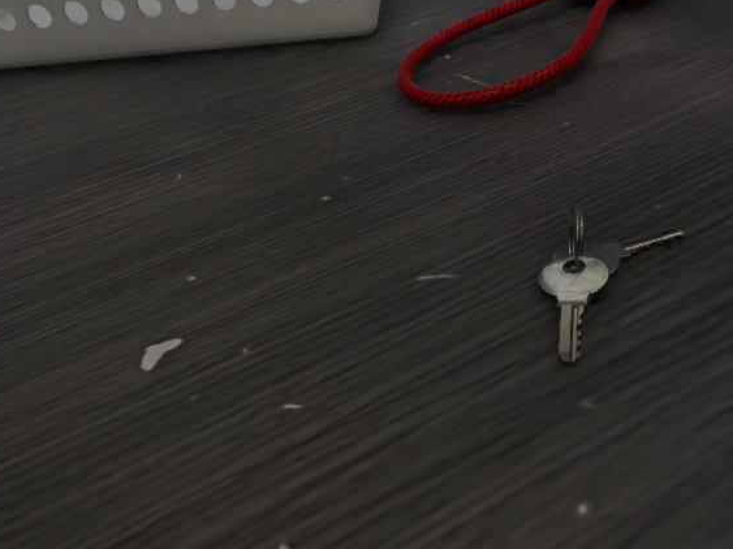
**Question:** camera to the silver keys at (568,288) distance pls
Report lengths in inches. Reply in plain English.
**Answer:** Seen from the camera, the silver keys at (568,288) lies at a depth of 6.4 inches.

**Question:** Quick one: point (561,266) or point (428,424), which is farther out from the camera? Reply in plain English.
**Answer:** Between point (428,424) and point (561,266), the one lying at greater depth is point (561,266).

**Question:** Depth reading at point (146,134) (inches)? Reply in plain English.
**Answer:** Point (146,134) is at a depth of 10.4 inches.

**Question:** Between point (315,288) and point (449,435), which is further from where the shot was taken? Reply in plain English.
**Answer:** Between point (449,435) and point (315,288), the more distant from the lens is point (315,288).

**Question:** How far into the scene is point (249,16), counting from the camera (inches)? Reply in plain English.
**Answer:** The range from the camera to point (249,16) is 12.2 inches.

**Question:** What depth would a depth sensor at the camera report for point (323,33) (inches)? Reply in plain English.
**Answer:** Point (323,33) is at a depth of 12.3 inches.

